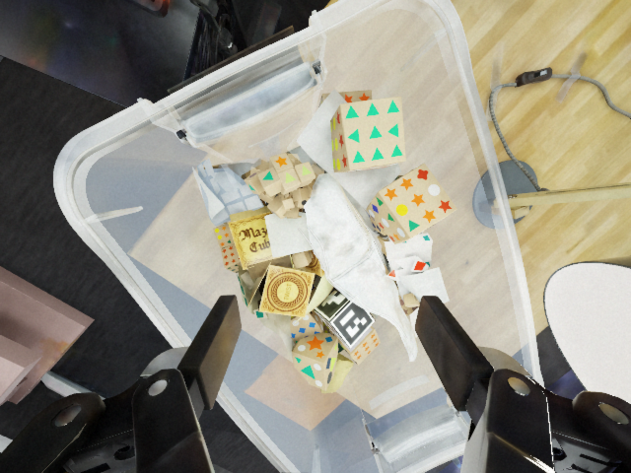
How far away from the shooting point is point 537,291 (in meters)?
0.569

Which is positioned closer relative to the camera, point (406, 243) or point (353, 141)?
point (353, 141)

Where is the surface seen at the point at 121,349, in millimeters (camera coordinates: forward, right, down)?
(1290, -1125, 655)

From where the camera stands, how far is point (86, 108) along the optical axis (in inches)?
38.34

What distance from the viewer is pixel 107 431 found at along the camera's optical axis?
5.6 centimetres

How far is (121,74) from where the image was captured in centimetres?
33.8

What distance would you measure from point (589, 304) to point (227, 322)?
0.289 meters

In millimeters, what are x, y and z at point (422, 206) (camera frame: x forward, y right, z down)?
(218, 105, -30)

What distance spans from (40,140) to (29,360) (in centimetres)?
94.6

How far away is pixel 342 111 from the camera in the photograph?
191mm

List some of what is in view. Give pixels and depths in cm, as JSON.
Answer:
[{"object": "tan patterned cube", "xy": [403, 218], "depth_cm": 21.7}, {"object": "puzzle box", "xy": [281, 299], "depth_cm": 27.3}, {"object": "tan patterned polyhedron", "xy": [307, 362], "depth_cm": 33.8}, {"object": "white plastic bag", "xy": [344, 231], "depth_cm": 23.1}]

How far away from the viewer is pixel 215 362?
3.15 inches

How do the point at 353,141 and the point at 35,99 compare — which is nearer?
the point at 353,141

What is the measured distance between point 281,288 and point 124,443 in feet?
0.710

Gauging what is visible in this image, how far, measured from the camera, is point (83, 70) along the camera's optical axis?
1.090 feet

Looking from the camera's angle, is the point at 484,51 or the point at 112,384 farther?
the point at 112,384

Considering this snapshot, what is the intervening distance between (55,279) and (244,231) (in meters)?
1.556

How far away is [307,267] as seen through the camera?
1.025ft
